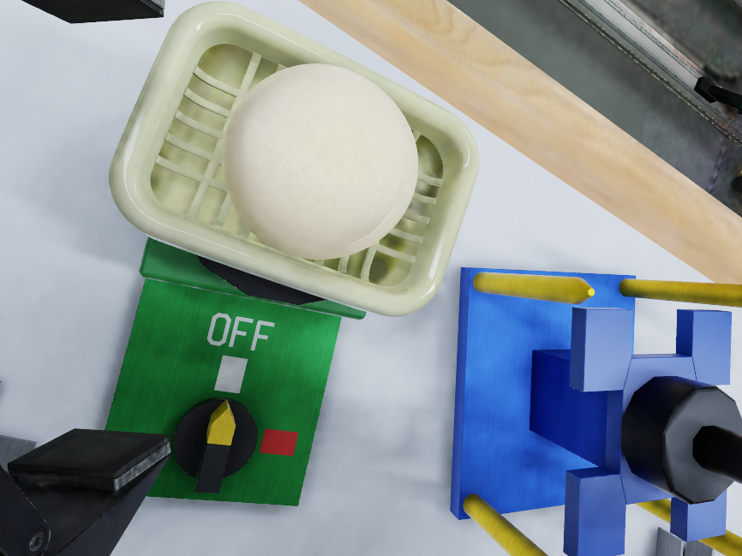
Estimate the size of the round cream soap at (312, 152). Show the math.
Real size: about 6.3 cm
Edge pixels: (263, 79), (373, 244)
Size in the image = sqrt((373 - 263)^2 + (244 - 79)^2) = 198 px
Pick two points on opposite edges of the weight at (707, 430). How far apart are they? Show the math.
Real size: about 5.8 cm
Edge pixels: (674, 495), (726, 394)
Size in the image = sqrt((726 - 674)^2 + (495 - 394)^2) = 114 px
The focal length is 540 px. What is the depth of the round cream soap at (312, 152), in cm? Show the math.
Depth = focal length * real size / size in the image = 540 * 6.3 / 198 = 17.2 cm
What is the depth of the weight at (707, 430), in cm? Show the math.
Depth = focal length * real size / size in the image = 540 * 5.8 / 114 = 27.5 cm
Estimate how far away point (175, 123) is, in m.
0.209
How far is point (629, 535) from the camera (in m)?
0.433
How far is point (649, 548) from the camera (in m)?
0.441
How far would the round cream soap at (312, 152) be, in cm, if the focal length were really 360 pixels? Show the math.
Depth = focal length * real size / size in the image = 360 * 6.3 / 198 = 11.5 cm
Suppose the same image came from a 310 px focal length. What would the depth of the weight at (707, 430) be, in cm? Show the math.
Depth = focal length * real size / size in the image = 310 * 5.8 / 114 = 15.8 cm
